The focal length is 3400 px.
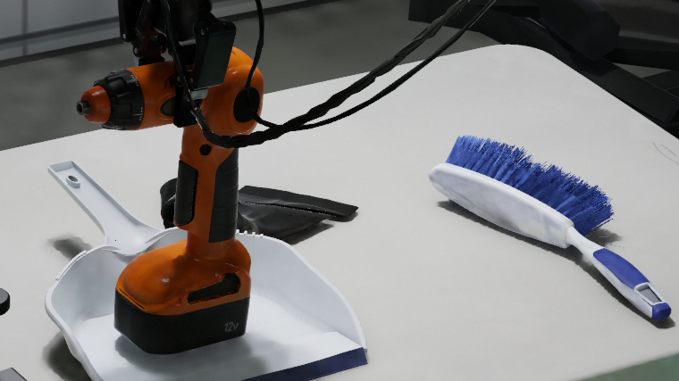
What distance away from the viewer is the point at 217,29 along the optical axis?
105.91 inches

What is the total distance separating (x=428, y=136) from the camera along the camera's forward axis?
3278 mm

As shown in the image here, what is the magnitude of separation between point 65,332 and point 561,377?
1.379 feet

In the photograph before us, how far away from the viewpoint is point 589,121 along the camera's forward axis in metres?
3.327

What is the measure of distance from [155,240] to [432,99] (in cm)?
49.5

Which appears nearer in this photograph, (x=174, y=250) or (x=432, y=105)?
(x=174, y=250)

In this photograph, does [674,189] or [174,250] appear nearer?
[174,250]

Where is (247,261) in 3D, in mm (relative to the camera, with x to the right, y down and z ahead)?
(-78, 60, 2860)

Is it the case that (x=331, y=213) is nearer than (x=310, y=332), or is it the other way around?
(x=310, y=332)

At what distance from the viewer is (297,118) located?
2590 mm

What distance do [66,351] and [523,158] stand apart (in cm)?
57.7

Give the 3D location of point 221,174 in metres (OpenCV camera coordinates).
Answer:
(-0.098, -0.013, 2.824)

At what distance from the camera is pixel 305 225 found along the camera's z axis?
10.089 ft

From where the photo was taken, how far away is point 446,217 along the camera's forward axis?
3128 mm

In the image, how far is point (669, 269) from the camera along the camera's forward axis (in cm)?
305.7

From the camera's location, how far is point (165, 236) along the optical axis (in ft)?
9.684

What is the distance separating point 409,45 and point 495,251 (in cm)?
53.0
